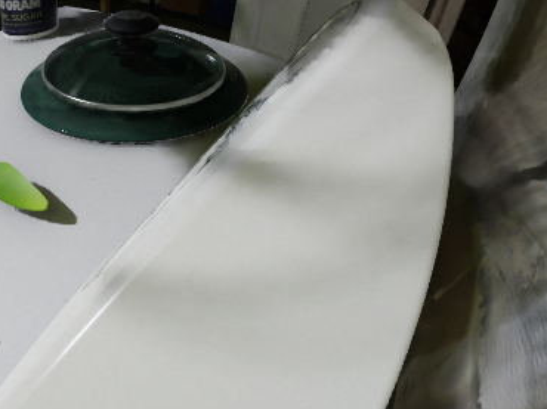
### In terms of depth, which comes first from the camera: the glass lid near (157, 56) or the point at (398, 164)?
point at (398, 164)

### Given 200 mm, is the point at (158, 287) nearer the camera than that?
yes

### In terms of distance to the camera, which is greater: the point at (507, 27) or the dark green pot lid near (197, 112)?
point at (507, 27)

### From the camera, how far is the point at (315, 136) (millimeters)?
95

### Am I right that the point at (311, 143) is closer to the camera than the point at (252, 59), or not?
yes

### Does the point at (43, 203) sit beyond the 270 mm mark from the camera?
no

